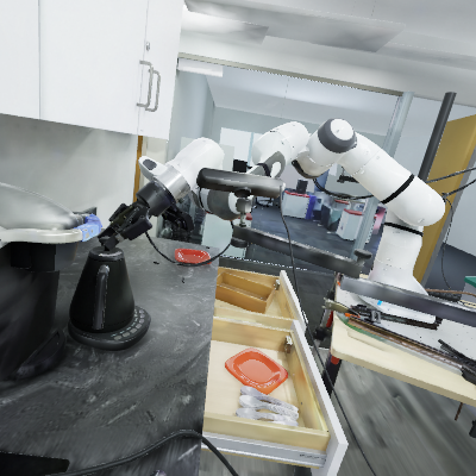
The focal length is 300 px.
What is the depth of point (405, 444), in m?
1.566
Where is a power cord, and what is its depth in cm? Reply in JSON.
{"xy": [150, 449], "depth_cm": 44.8}
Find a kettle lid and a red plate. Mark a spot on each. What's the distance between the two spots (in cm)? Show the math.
Kettle lid: pixel (105, 256), depth: about 63.7 cm
Red plate: pixel (261, 379), depth: about 85.3 cm
Difference in the image plane: about 51.8 cm
Depth difference = 85.3 - 63.7 = 21.6 cm
Straight-line distance = sqrt(difference in the image plane^2 + depth difference^2) = sqrt(51.8^2 + 21.6^2) = 56.1 cm
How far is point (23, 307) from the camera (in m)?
0.534
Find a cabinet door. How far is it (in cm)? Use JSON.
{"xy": [106, 39], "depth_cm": 56.2}
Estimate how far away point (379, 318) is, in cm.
90.9
